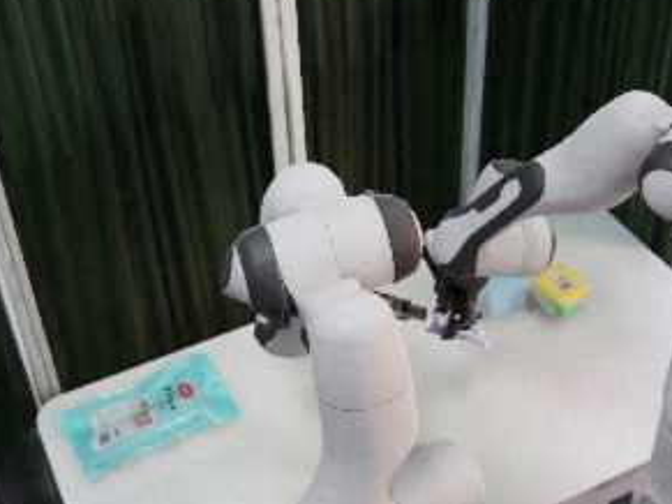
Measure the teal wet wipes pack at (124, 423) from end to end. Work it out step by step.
Real size ≈ 27.8 cm
Endpoints: (71, 448), (223, 379)
Size in pixels = √((223 - 71)² + (448 - 379)²) = 167 px
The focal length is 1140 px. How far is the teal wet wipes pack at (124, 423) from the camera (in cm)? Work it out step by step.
Distance = focal length × real size / size in pixels = 1140 × 27.8 / 167 = 189.8 cm
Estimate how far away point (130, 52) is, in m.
1.85
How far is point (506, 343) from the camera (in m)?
2.05
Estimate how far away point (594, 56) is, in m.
2.24
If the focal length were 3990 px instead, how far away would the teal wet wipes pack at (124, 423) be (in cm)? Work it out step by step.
Distance = focal length × real size / size in pixels = 3990 × 27.8 / 167 = 664.2 cm
